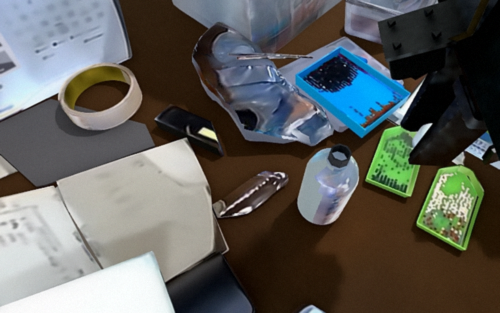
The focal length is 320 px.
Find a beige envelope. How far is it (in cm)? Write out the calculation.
Pixel: (147, 212)
Edges: (86, 240), (210, 196)
Apparent span = sqrt((210 - 86)**2 + (240 - 196)**2) = 132 px
True span ~ 12.5 cm
Distance = focal length * true span / apparent span = 320 * 12.5 / 132 = 30.3 cm
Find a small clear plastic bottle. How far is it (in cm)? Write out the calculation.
Pixel: (330, 170)
Edges: (305, 170), (350, 196)
Apparent span = sqrt((350 - 305)**2 + (196 - 170)**2) = 52 px
True span ~ 4.4 cm
Distance = focal length * true span / apparent span = 320 * 4.4 / 52 = 27.1 cm
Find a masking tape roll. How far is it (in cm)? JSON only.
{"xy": [105, 68], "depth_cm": 42.2}
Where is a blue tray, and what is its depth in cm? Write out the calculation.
Pixel: (346, 82)
Edges: (318, 60), (387, 116)
Apparent span = sqrt((387 - 318)**2 + (116 - 60)**2) = 89 px
True span ~ 11.3 cm
Distance = focal length * true span / apparent span = 320 * 11.3 / 89 = 40.6 cm
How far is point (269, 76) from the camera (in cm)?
36.5
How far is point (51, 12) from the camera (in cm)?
36.8
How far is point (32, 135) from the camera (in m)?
0.391
